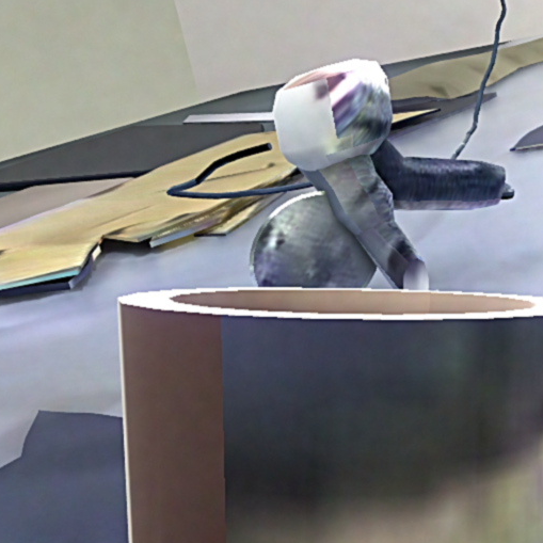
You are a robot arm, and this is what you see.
Would you say the dark flat strip @ (11,504) or the spot at pixel (355,126) is farther from the camera?
the spot at pixel (355,126)
From the dark flat strip @ (11,504), how far is the spot at pixel (506,350)? Report lengths in millimeters.
around 514 mm
depth check: the spot at pixel (15,488) beyond the spot at pixel (506,350)?
yep
Tell me the distance from the viewpoint to the spot at pixel (197,260). Report lengths in millimeters.
around 1112 mm
How far away does the spot at pixel (144,188) sit from the point where this was shot? Report lengths in millimeters.
around 1702 mm
Where along the depth axis is the spot at pixel (529,520), counting from the camera? Report lengths in millimeters.
around 87 mm
What is the distance between the spot at pixel (144,188) and the spot at pixel (529,520), measured point to point? Report lengths in millimeters.
around 1647 mm
